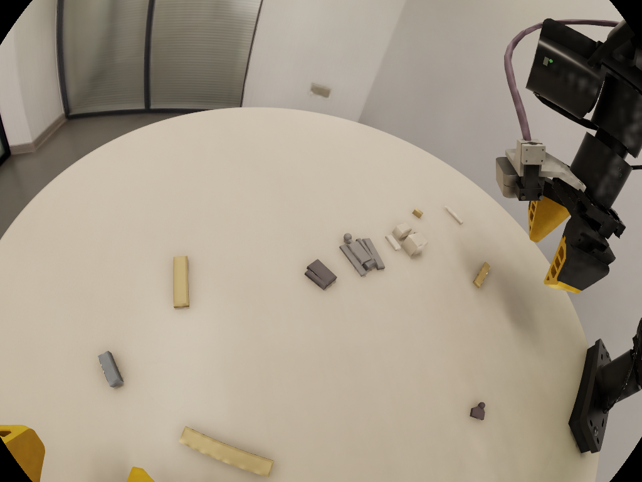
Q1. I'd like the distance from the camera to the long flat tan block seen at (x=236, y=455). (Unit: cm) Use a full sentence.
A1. Looking through the camera, the long flat tan block seen at (x=236, y=455) is about 10.1 cm away.

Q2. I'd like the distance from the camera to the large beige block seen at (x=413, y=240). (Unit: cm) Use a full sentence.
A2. Looking through the camera, the large beige block seen at (x=413, y=240) is about 23.9 cm away.

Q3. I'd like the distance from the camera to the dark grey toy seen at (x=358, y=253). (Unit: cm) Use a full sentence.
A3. Looking through the camera, the dark grey toy seen at (x=358, y=253) is about 22.2 cm away.

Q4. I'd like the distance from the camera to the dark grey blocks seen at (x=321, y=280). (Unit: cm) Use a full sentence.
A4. Looking through the camera, the dark grey blocks seen at (x=321, y=280) is about 19.4 cm away.

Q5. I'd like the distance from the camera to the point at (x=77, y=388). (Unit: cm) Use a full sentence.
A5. Looking through the camera, the point at (x=77, y=388) is about 8.9 cm away.

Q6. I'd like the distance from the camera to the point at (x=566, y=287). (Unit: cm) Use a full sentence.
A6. Looking through the camera, the point at (x=566, y=287) is about 15.4 cm away.

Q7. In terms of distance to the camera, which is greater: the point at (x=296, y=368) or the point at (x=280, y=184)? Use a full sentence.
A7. Between the point at (x=296, y=368) and the point at (x=280, y=184), the more distant from the lens is the point at (x=280, y=184).

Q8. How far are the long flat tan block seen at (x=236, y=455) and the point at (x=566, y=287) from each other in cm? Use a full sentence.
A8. The distance separating the long flat tan block seen at (x=236, y=455) and the point at (x=566, y=287) is roughly 27.9 cm.

